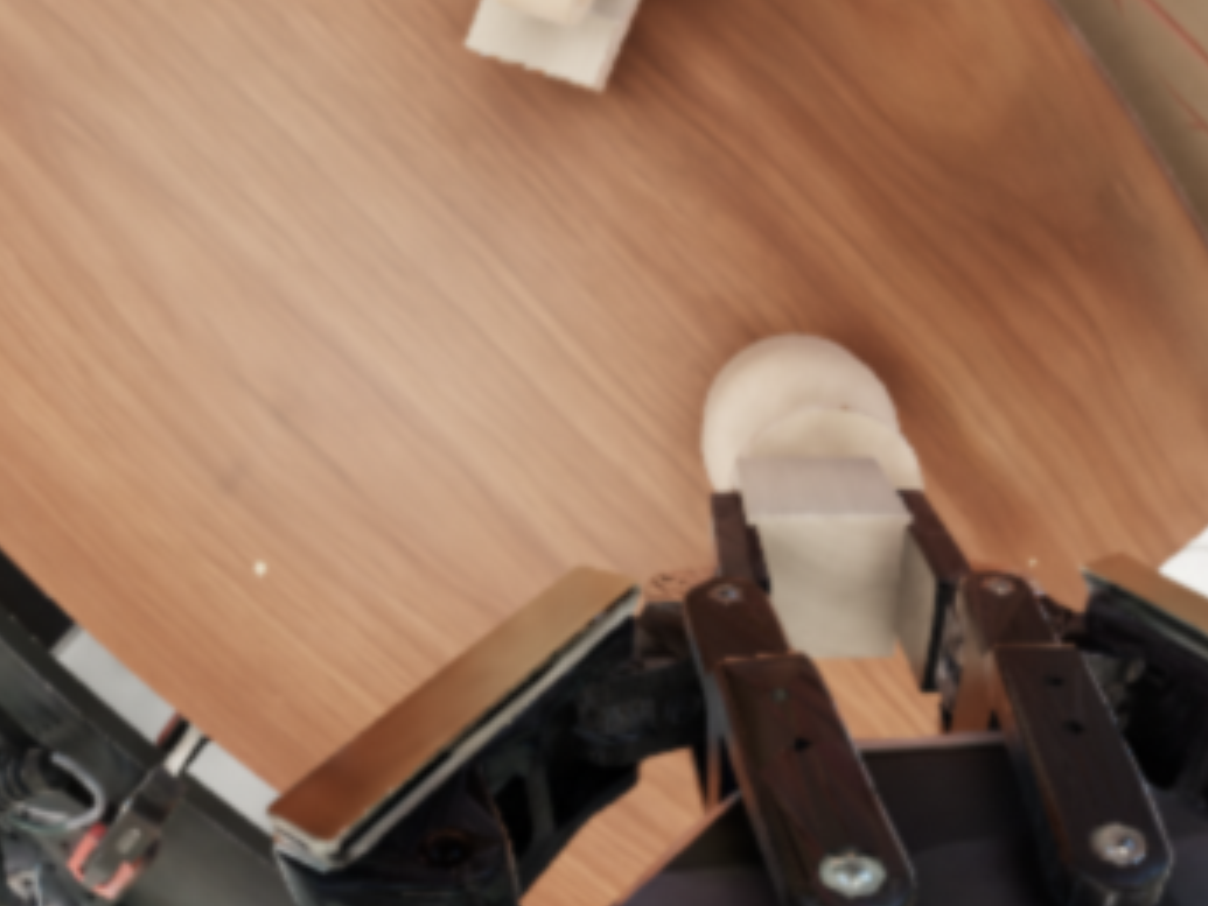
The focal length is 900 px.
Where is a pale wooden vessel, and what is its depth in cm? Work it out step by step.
Position in the image: (786, 379)
Endpoints: (704, 414), (895, 414)
Size in pixels = 895 − 704 = 191 px
Real size ≈ 4.4 cm
Distance = focal length × real size ÷ size in pixels = 900 × 4.4 ÷ 191 = 20.7 cm
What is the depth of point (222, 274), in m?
0.206
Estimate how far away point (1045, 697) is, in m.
0.095
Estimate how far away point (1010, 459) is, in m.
0.241
